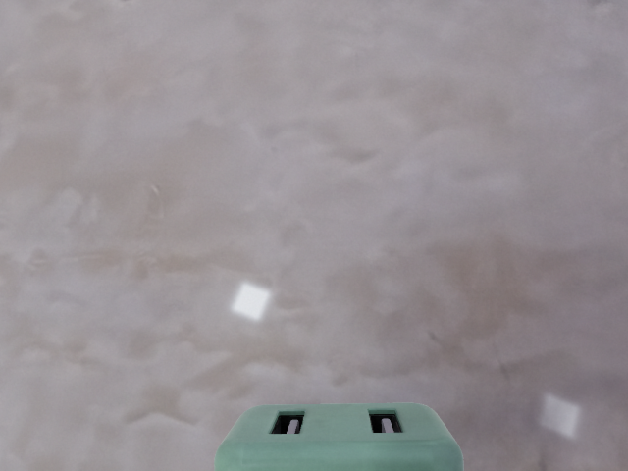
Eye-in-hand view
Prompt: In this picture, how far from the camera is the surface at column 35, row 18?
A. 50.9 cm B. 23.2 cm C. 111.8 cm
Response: B

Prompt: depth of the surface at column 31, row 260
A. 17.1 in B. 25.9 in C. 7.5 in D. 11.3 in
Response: C

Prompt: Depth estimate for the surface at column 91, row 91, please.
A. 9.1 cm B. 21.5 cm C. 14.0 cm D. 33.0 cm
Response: B

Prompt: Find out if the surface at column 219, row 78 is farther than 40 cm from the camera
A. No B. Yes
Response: A

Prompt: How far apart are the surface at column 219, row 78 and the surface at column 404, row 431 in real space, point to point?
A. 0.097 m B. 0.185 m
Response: B

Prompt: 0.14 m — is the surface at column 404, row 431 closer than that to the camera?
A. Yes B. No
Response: A

